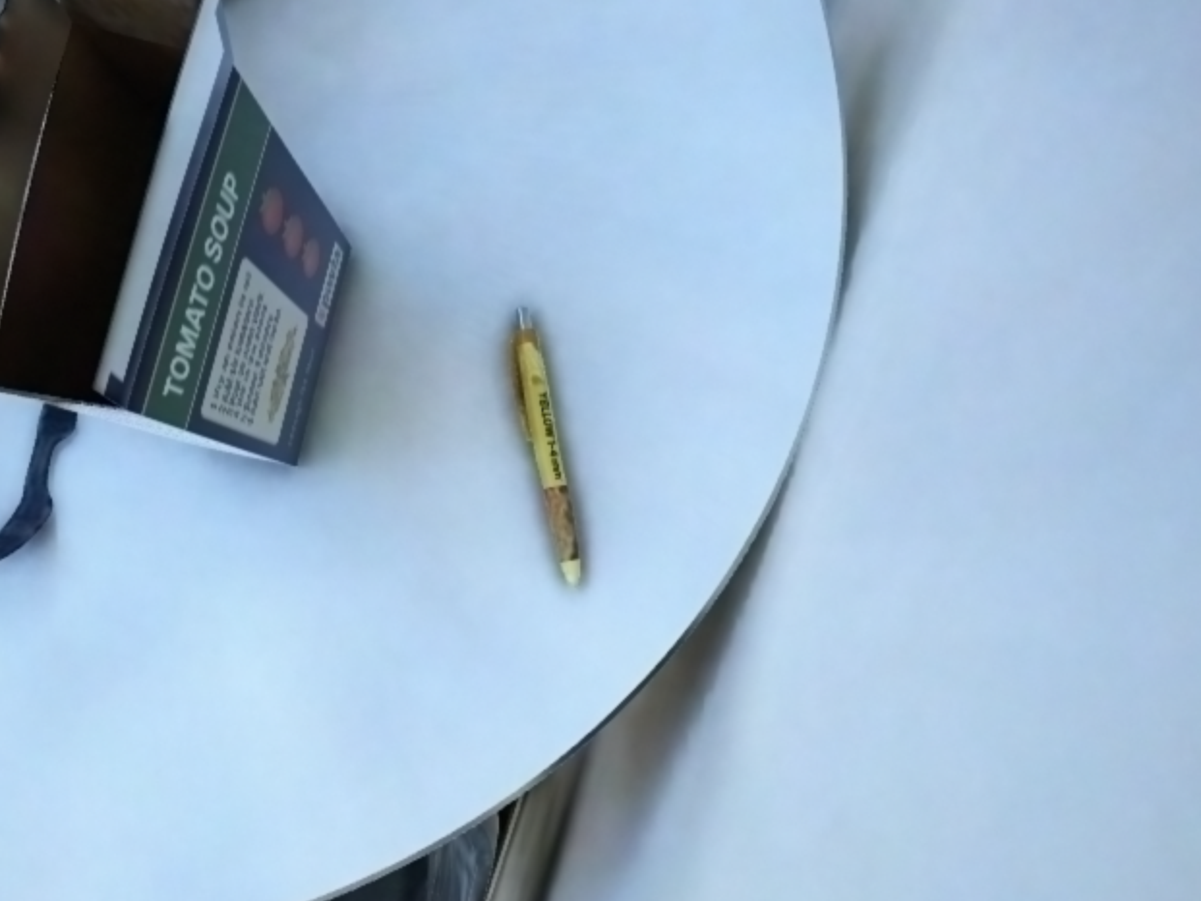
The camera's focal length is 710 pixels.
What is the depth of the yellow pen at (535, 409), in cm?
33.8
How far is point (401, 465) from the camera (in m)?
0.335
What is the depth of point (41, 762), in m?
0.308
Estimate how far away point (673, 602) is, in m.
0.352
